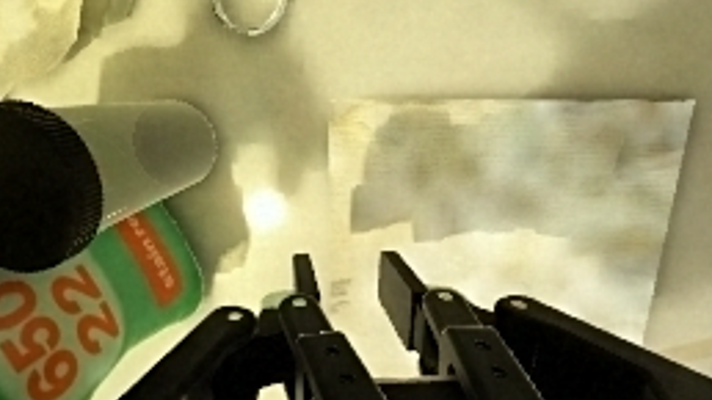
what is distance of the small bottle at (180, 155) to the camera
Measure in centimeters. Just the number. 16.3
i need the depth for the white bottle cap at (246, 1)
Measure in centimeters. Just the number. 18.5
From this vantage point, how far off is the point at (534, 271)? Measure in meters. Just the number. 0.208
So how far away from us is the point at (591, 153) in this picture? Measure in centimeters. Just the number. 19.4
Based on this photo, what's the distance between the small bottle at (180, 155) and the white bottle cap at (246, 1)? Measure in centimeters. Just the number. 7.8
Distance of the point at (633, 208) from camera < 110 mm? No
